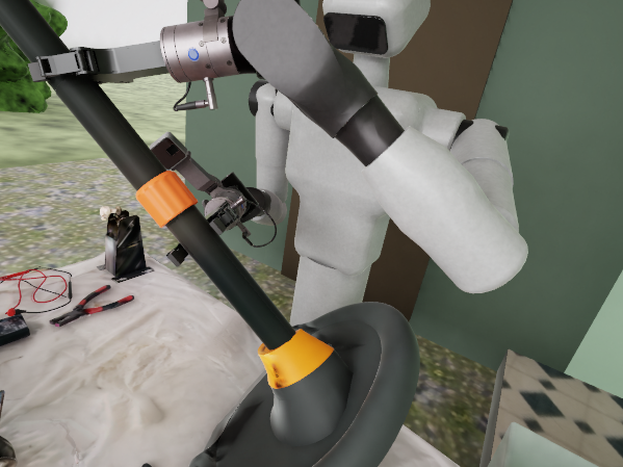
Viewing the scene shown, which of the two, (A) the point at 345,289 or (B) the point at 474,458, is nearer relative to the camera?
(A) the point at 345,289

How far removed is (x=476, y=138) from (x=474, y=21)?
1315 millimetres

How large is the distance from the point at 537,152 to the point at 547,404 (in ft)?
3.537

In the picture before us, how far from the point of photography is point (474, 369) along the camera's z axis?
1922mm

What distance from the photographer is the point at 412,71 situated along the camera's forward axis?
5.685ft

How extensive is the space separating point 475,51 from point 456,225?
5.060ft

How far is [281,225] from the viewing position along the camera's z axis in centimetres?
243.0

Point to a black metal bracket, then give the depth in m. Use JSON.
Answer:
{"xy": [120, 231], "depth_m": 0.955}

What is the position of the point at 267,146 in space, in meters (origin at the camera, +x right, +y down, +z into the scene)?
(-0.103, -0.204, 0.854)

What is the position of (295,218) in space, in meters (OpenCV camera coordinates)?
(-0.101, -0.092, 2.317)

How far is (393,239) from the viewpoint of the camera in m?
2.009

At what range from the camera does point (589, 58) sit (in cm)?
142.3

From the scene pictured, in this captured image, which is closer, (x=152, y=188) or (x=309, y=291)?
(x=152, y=188)

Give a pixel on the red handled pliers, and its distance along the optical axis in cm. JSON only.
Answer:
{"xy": [62, 319], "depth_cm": 79.5}

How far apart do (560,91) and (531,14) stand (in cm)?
32.6

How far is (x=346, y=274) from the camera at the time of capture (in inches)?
30.81

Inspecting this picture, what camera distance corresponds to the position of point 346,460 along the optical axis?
1.199ft

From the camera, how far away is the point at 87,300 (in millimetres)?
875

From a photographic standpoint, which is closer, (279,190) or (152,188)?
(152,188)
